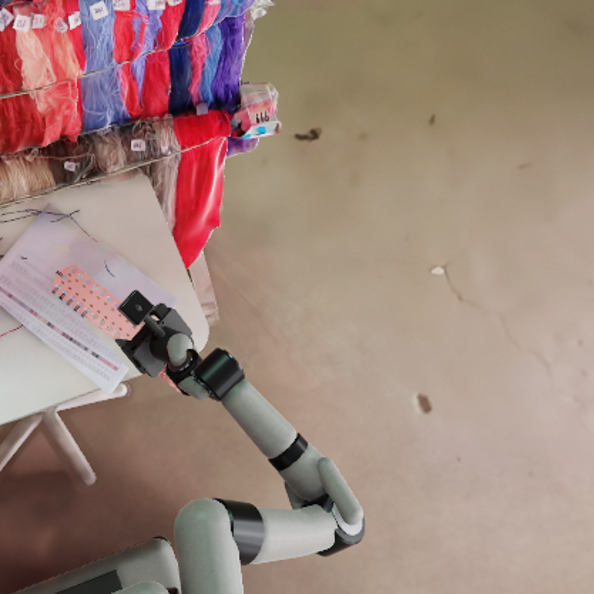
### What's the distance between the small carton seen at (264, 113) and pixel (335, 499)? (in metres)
approximately 0.71 m

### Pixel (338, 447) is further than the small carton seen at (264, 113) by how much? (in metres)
approximately 0.90 m

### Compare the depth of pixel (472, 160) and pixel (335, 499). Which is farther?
pixel (472, 160)

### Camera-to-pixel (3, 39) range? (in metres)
approximately 1.61 m

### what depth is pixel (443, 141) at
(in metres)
approximately 3.20 m

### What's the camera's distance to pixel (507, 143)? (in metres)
approximately 3.24 m

